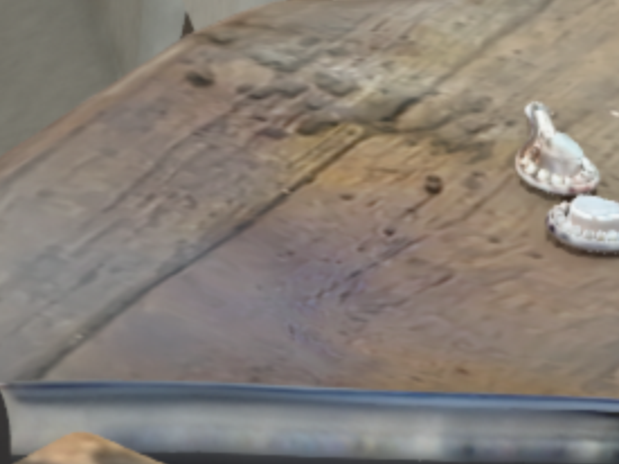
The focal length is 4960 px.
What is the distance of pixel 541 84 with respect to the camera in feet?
2.084

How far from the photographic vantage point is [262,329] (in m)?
0.562

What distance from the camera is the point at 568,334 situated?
0.575 meters

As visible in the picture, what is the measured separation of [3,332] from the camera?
55.0cm

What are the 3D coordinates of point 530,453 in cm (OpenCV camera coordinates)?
(2.4, 2.4, 53.0)

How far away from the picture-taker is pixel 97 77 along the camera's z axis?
4.527ft

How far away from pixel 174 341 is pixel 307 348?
0.016 m

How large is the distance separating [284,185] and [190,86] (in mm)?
25

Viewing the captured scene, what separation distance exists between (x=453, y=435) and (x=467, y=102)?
0.349 feet

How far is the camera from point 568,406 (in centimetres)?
53.4

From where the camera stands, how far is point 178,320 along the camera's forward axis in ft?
1.837

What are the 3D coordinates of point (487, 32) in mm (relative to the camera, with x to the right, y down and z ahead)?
(23, -26, 646)

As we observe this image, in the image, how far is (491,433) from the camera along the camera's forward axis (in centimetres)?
52.9

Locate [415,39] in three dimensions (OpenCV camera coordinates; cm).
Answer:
(1.4, -2.5, 64.0)

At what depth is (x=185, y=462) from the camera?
517 mm

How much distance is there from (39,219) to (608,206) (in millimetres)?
70
